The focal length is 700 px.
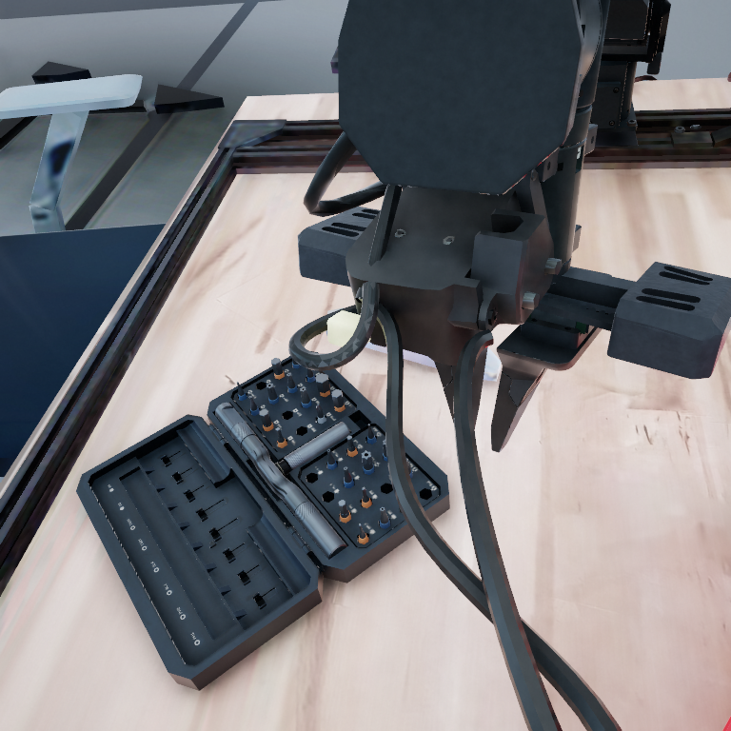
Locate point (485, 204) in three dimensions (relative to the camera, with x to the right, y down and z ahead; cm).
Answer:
(4.1, -5.5, 23.5)

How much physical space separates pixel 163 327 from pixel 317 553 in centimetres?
26.6

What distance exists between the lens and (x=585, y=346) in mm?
283

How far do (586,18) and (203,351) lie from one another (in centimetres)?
41.7

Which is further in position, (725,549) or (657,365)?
(725,549)

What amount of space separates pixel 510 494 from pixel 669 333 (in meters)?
0.20

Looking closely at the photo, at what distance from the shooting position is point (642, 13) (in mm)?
533

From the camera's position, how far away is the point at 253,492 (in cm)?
41.7

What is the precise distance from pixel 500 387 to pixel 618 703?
0.16 meters

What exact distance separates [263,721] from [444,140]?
29.4 cm

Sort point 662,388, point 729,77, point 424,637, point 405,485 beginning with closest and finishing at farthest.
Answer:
point 405,485, point 424,637, point 662,388, point 729,77

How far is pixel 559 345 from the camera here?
27.8cm

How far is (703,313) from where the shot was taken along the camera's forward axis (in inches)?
9.33

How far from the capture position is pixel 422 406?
0.47 m

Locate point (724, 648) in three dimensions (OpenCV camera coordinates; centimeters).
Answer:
(17.6, 13.9, 34.1)

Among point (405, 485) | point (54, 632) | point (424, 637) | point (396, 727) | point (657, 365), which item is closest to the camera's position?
point (405, 485)

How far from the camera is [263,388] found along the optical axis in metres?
0.49

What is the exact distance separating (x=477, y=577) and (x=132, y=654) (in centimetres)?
28.5

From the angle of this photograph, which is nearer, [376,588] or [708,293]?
[708,293]

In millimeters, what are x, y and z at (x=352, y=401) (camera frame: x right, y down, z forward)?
(-9, 24, 461)

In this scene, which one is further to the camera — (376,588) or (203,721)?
(376,588)

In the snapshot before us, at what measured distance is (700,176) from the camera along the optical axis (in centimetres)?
62.9

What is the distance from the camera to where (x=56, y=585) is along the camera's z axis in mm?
409
